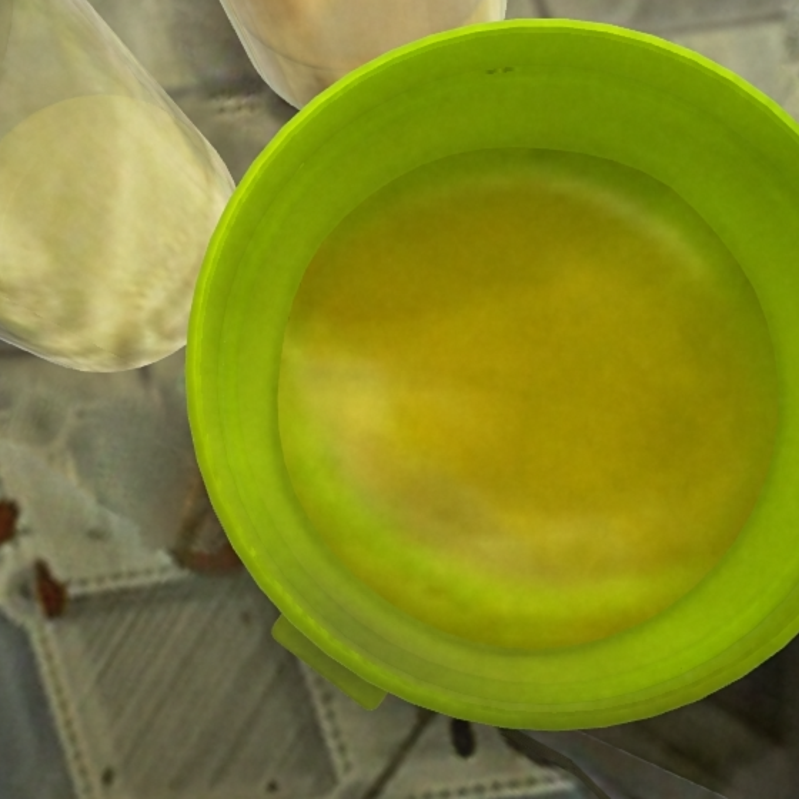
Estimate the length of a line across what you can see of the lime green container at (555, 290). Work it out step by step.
True size: about 12.7 cm
Opposite edges: (546, 18), (546, 730)
Size in pixels = 730 - 18 = 712 px
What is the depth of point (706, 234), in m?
0.313
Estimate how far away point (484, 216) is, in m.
0.318
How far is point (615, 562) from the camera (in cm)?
30.9
